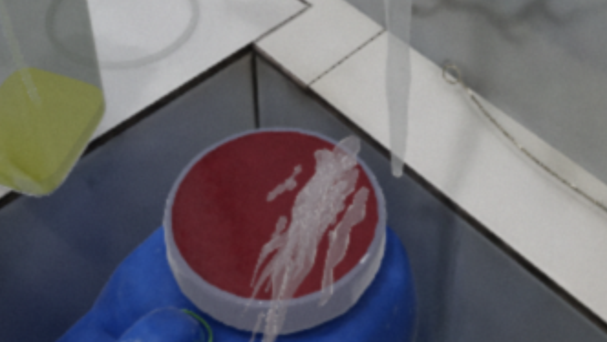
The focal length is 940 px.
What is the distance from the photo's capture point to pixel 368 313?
554 mm

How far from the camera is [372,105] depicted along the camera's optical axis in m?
0.646

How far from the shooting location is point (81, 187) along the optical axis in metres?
0.644

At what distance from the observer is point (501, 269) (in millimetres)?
596

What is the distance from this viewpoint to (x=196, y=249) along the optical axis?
20.83 inches

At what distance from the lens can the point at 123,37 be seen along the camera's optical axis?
0.685 meters

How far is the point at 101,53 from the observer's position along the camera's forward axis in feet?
2.213

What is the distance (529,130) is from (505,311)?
0.399 feet

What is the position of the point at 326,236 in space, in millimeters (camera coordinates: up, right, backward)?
(-37, 13, -532)

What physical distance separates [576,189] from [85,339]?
0.318 metres

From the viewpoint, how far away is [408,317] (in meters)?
0.581

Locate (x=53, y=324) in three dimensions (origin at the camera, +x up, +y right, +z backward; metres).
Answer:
(-0.110, -0.180, -0.702)

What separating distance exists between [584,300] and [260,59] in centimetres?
28.8

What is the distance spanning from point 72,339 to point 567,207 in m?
0.316

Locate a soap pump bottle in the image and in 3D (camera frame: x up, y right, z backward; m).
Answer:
(26, 108), at (0.035, -0.154, -0.529)
